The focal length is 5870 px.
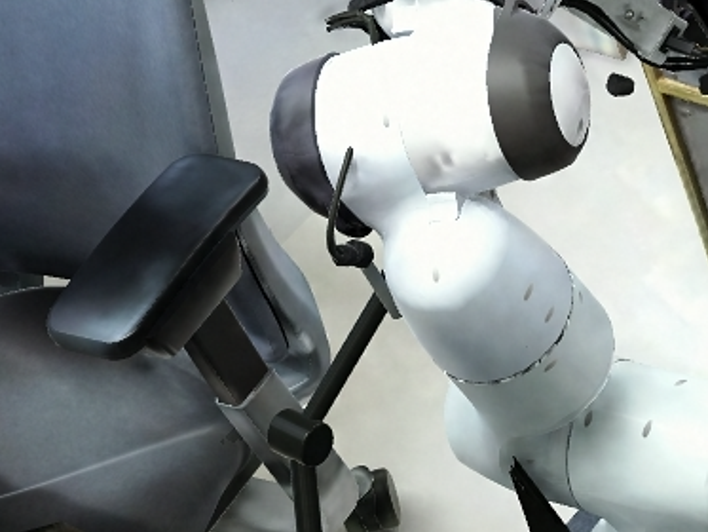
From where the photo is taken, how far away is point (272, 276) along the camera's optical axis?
16.866ft

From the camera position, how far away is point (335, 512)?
5.17 m

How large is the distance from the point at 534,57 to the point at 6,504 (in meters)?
1.45

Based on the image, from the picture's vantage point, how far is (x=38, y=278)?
547.4cm

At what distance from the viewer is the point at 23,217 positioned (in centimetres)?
530.9

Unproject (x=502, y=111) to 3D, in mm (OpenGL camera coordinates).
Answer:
(96, 100, -3813)

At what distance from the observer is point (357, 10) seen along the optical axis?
3905 millimetres

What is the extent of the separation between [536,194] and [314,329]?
0.81 m

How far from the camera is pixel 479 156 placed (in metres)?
3.83

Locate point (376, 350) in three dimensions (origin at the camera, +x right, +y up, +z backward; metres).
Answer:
(0.023, -0.085, -5.893)

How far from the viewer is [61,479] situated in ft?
16.92

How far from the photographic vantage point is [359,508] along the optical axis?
5.66 meters

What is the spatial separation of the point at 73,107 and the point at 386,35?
1.23 meters

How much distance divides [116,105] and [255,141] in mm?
1097

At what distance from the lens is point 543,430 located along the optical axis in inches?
156.47

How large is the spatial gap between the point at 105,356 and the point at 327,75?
102.6 cm

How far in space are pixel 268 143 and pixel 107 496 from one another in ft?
3.68

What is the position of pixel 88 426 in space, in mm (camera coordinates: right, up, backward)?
(-235, -142, -5211)
